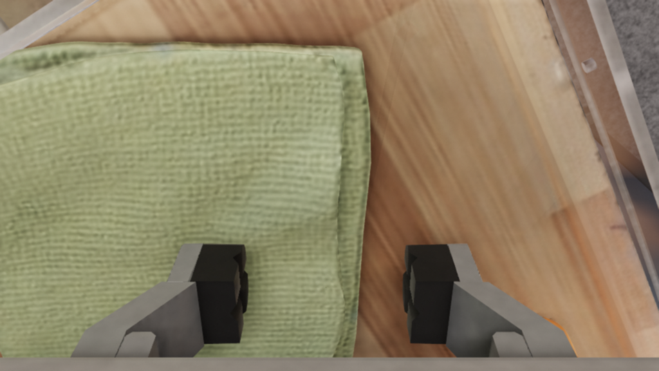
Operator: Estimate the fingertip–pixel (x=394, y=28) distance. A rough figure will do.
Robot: about 6 cm
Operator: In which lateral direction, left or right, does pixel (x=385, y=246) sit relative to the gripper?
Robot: right
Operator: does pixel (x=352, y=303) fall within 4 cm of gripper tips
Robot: yes
